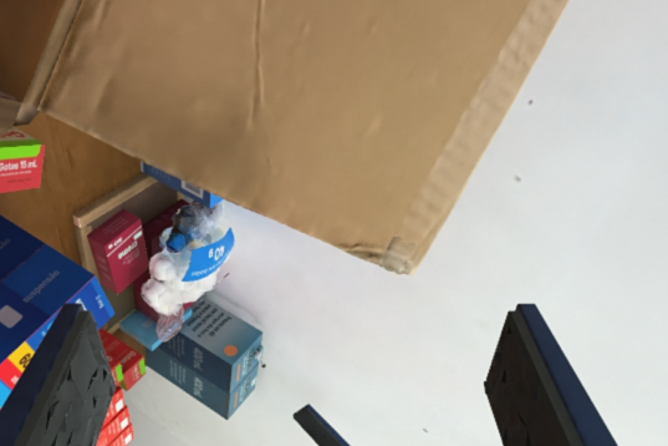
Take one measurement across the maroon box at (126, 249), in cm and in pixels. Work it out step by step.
Actual span ≈ 5.9 cm
Endpoints: (94, 259), (145, 244)
Apparent span = √((145 - 94)² + (259 - 244)²) = 53 px
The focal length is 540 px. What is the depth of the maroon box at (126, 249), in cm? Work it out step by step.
Distance from the camera = focal length · actual span / apparent span = 540 · 5.9 / 53 = 60.1 cm
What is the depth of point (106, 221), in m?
0.590
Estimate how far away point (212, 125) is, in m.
0.146
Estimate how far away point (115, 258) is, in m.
0.593
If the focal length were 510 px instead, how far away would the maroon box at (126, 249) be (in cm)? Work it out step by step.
Distance from the camera = focal length · actual span / apparent span = 510 · 5.9 / 53 = 56.8 cm
